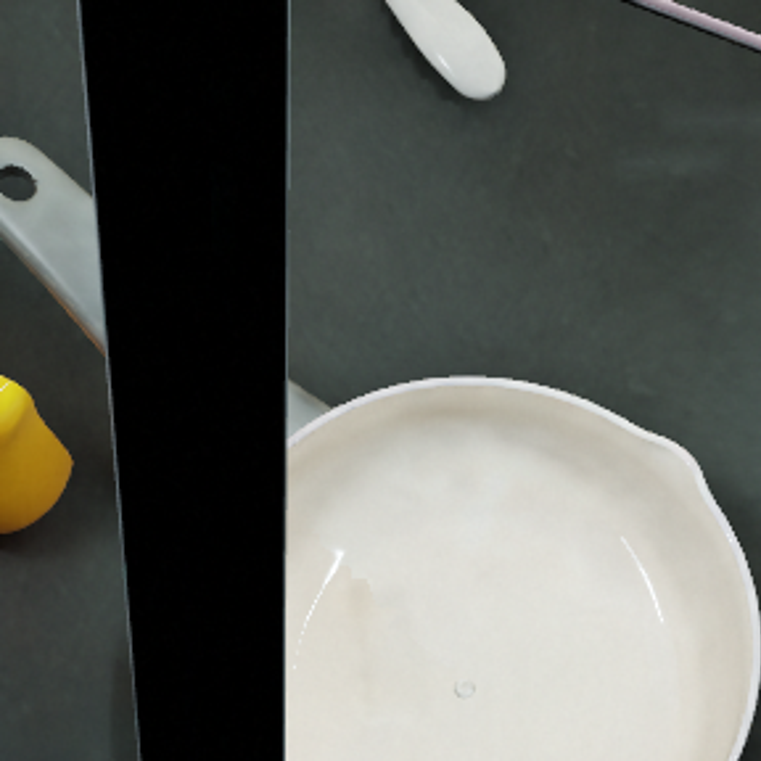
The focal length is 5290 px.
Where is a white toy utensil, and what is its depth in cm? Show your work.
Location: (432, 27)
Edges: (428, 59), (475, 21)
Size in the image = √((475 - 428)² + (59 - 21)²) = 60 px
True size ≈ 1.3 cm
Distance = focal length · true size / size in the image = 5290 · 1.3 / 60 = 114.6 cm
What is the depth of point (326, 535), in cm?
110.0
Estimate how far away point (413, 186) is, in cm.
113.6
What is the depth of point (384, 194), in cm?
113.5
